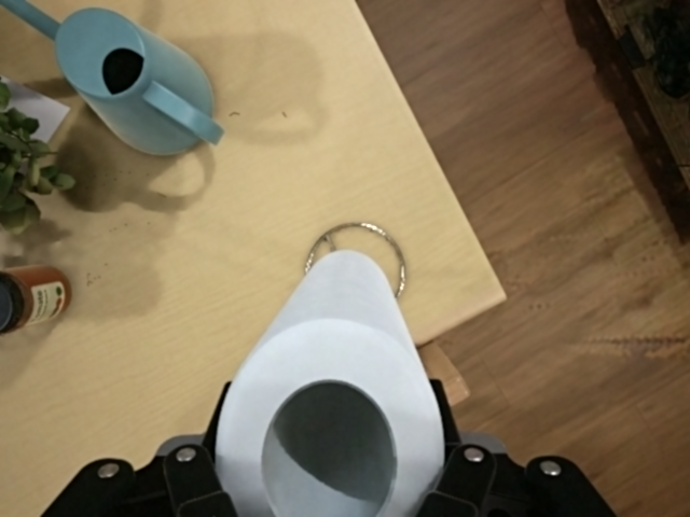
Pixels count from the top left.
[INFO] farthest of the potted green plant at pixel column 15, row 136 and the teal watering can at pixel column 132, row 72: the teal watering can
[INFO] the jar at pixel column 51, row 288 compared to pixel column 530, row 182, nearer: the jar at pixel column 51, row 288
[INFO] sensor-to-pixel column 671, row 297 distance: 1496 mm
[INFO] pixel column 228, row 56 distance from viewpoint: 711 mm
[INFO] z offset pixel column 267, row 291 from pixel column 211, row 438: 575 mm
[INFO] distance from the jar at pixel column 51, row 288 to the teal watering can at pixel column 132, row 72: 292 mm
